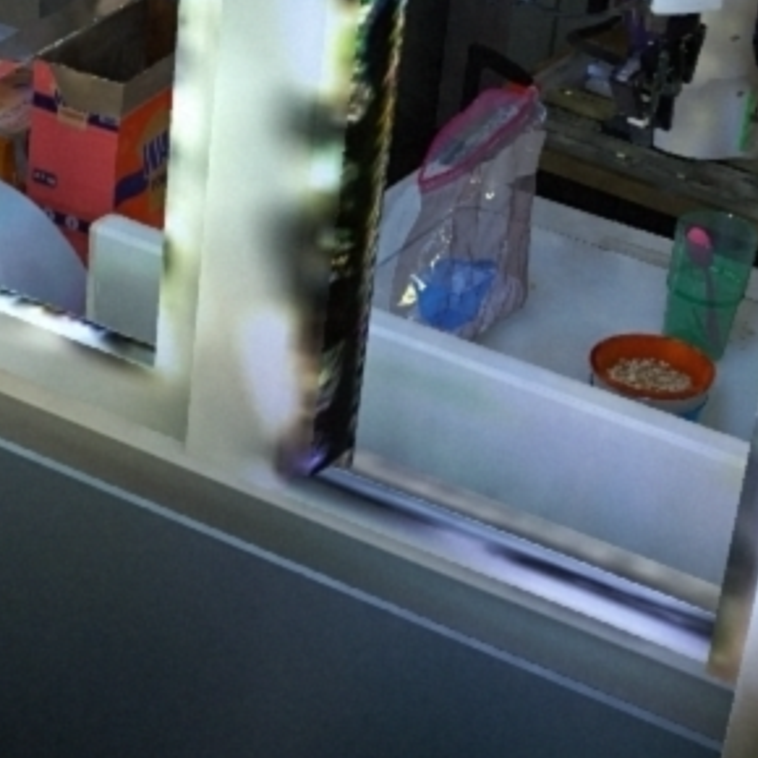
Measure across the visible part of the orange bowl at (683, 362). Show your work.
Physical size ~ 12.1 cm
Edges: (590, 367), (715, 367)
Size in the image = 715 - 590 = 125 px
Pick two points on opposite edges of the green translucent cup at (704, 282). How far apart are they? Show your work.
Physical size ~ 7.7 cm
Edges: (669, 273), (744, 294)
Size in the image = sqrt((744 - 669)**2 + (294 - 273)**2) = 78 px
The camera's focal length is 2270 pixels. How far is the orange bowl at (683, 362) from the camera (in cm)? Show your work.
Depth = focal length * physical size / size in the image = 2270 * 12.1 / 125 = 219.7 cm
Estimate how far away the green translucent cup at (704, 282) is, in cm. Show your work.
Depth = focal length * physical size / size in the image = 2270 * 7.7 / 78 = 224.1 cm
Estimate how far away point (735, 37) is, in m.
2.815
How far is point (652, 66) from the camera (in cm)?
210.4
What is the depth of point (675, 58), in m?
2.132
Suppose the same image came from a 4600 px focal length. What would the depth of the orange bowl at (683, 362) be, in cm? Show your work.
Depth = focal length * physical size / size in the image = 4600 * 12.1 / 125 = 445.3 cm
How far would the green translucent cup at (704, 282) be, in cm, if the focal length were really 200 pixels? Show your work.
Depth = focal length * physical size / size in the image = 200 * 7.7 / 78 = 19.7 cm
